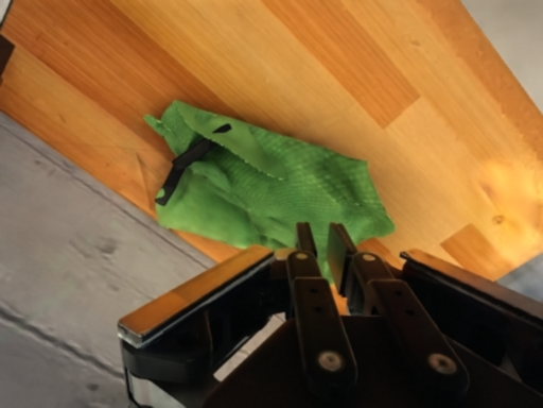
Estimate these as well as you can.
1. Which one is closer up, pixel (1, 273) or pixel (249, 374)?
Pixel (249, 374).
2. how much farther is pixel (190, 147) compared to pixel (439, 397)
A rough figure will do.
Roughly 5 inches.
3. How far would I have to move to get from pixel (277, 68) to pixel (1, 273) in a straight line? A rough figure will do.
Roughly 7 inches.
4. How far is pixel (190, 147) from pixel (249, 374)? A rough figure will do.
Roughly 6 inches.
